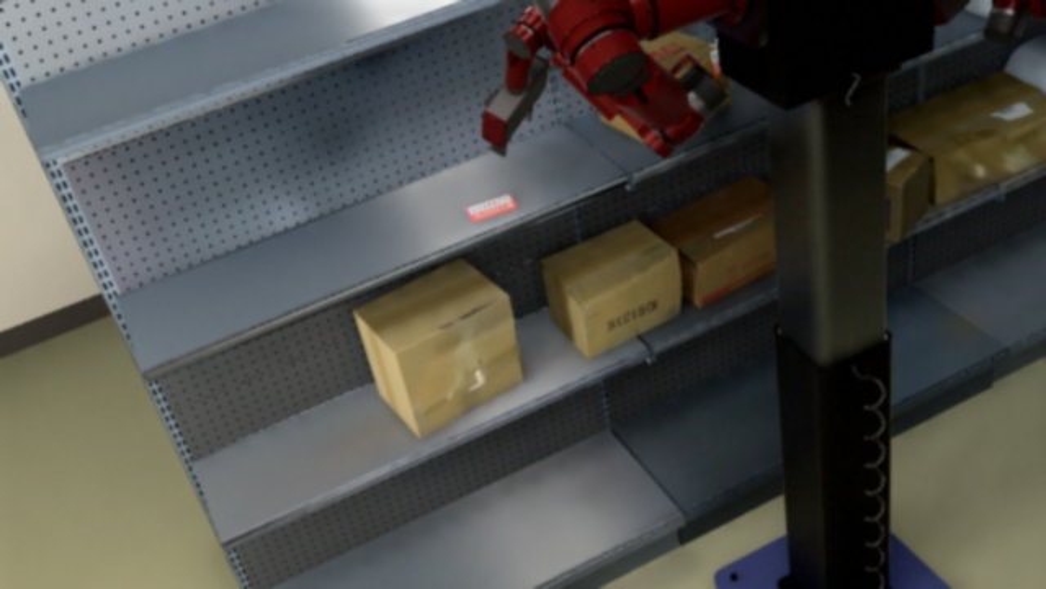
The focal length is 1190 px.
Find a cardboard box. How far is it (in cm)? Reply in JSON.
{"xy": [616, 270], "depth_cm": 252.7}
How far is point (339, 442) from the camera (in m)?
2.491
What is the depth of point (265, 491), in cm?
240.8
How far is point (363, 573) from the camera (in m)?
2.806
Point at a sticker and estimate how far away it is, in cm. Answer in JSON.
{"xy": [507, 205], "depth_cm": 227.3}
